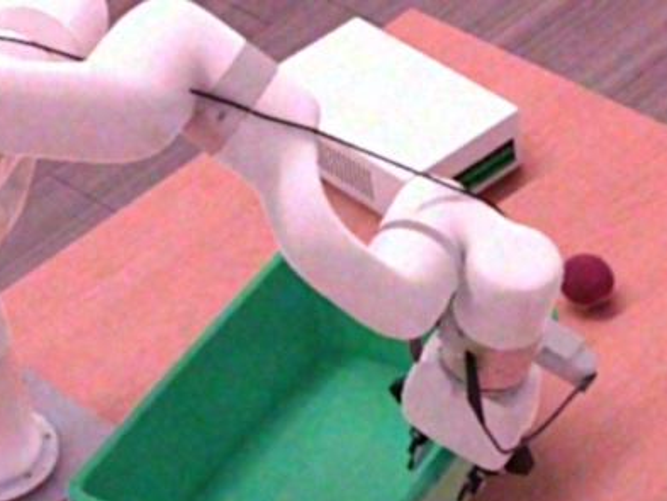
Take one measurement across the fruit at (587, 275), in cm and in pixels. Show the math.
Actual size ≈ 5.3 cm
Edges: (587, 253), (587, 307)
Size in the image = 307 - 253 = 54 px
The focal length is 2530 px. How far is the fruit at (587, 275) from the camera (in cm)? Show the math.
Depth = focal length * actual size / size in the image = 2530 * 5.3 / 54 = 248.3 cm
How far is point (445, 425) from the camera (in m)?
2.158
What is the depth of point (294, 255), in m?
1.999
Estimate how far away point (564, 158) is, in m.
2.696
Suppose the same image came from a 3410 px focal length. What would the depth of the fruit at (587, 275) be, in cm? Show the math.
Depth = focal length * actual size / size in the image = 3410 * 5.3 / 54 = 334.7 cm
